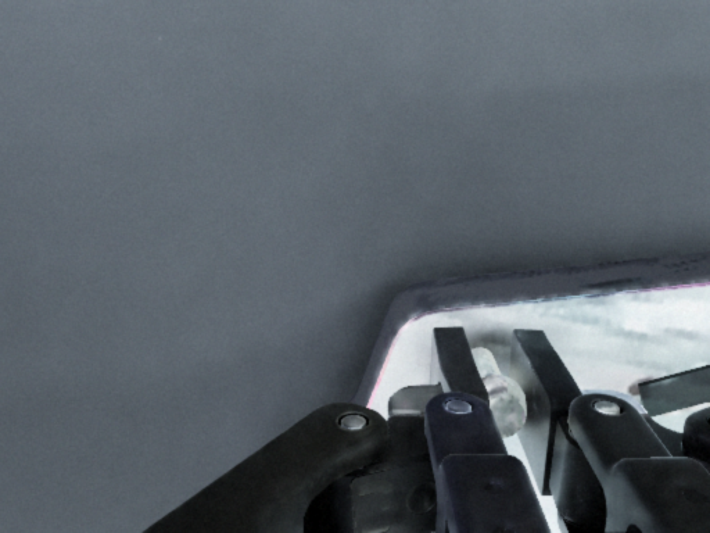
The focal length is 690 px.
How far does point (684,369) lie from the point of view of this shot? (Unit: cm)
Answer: 17.6 cm
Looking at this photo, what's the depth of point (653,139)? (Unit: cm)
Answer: 18.9 cm
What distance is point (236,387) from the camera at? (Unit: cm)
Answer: 21.2 cm
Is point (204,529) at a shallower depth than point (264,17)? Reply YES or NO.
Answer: YES
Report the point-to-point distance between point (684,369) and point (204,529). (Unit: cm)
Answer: 13.4 cm
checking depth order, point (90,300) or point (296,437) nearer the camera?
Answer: Point (296,437)
